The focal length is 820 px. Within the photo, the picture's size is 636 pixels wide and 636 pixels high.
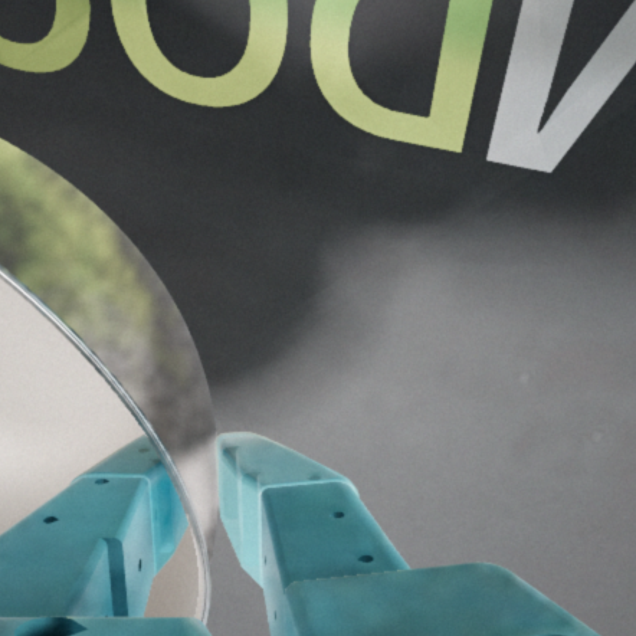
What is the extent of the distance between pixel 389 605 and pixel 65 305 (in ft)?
0.178

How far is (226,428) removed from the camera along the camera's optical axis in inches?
8.89

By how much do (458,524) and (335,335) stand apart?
6.9cm

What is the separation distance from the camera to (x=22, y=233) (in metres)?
0.096

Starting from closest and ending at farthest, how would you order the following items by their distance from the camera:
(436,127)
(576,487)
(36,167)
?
(36,167)
(436,127)
(576,487)

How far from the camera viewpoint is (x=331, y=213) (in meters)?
0.174

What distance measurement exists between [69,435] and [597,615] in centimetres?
15.6

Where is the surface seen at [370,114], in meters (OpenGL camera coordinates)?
(0.010, 0.039, -0.157)

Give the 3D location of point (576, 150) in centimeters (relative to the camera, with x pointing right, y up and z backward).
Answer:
(4.8, 3.1, -15.1)

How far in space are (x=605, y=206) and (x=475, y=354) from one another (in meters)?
0.047

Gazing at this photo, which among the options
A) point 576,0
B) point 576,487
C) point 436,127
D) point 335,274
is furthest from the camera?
point 576,487

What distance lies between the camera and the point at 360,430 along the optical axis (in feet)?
0.696

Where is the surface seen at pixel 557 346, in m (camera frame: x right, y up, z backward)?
(0.052, -0.006, -0.179)

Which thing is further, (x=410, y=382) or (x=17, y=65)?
(x=410, y=382)

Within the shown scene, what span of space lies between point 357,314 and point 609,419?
62 mm

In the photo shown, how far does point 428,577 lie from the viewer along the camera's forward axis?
0.209 feet

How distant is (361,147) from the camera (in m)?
0.162

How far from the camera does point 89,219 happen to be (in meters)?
0.112

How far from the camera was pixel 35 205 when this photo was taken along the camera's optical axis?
10.3 cm

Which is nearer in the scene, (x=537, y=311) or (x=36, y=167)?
(x=36, y=167)

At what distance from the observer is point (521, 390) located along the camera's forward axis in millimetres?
190

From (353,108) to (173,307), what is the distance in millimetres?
59

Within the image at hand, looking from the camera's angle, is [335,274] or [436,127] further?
[335,274]
